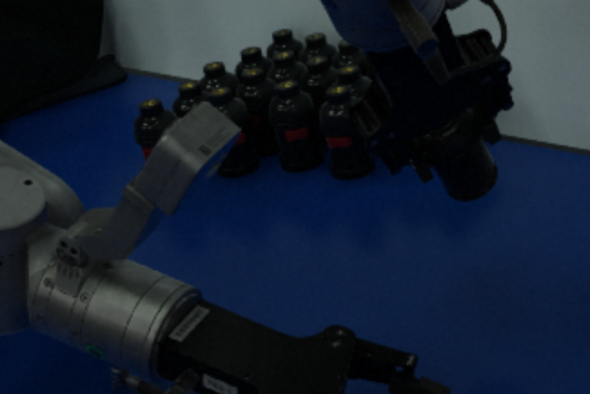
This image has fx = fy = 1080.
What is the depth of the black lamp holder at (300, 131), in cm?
90.2
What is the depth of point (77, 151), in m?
1.036
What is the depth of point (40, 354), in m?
0.747
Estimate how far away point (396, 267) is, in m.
0.777
